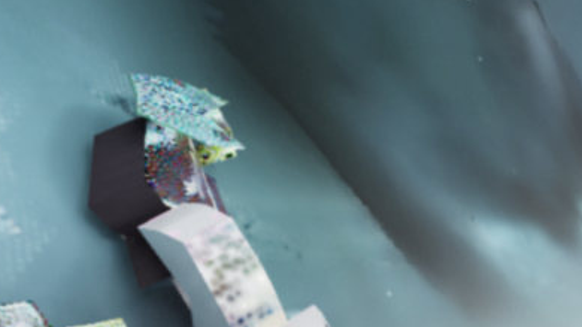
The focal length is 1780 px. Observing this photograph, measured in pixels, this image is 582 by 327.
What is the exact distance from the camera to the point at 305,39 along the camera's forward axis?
0.723m

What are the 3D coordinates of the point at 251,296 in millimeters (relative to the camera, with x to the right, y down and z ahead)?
(-11, 38, 511)

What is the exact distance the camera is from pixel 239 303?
509 mm

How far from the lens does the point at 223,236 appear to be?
508mm

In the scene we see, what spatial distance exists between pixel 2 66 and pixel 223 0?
0.160 m

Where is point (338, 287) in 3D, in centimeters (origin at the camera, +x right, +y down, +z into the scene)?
(1.7, 4.4, 64.0)

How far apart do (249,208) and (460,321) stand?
132 mm

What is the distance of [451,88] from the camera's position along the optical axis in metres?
0.827

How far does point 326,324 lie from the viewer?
514 mm

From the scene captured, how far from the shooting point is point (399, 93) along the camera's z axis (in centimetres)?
77.4

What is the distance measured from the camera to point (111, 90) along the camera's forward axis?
0.580 metres

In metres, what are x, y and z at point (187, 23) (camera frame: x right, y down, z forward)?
(-0.038, -0.051, 0.646)

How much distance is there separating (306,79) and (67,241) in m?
0.207

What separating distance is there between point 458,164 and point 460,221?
0.039 meters

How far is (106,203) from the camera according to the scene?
0.528m

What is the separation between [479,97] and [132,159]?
345mm

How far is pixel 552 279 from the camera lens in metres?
0.811

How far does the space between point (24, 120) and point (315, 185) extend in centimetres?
16.2
